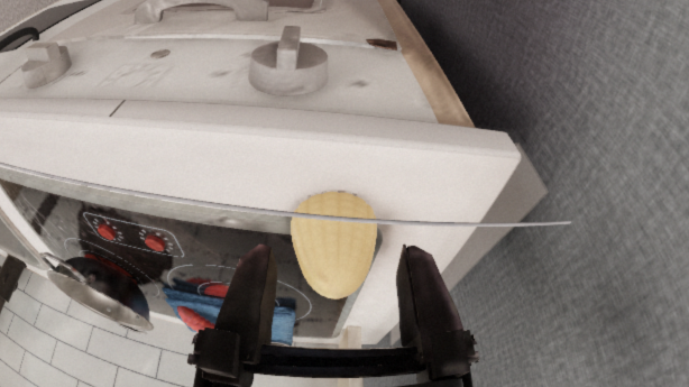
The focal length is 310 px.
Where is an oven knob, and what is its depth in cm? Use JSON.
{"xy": [309, 74], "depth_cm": 13.7}
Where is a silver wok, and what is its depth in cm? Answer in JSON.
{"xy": [104, 279], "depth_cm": 15.3}
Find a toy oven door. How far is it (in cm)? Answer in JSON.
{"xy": [358, 21], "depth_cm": 23.9}
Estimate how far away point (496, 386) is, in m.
0.178
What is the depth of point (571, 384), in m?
0.107
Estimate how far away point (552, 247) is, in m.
0.165
